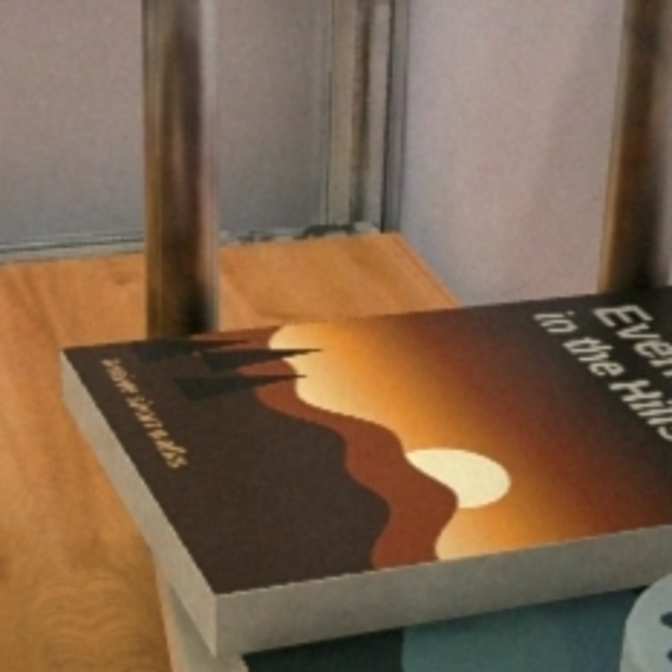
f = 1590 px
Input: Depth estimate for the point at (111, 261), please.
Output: 81.8 cm.
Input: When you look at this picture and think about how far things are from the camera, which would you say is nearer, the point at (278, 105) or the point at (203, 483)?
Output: The point at (203, 483).
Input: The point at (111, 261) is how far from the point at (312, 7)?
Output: 18.2 cm.
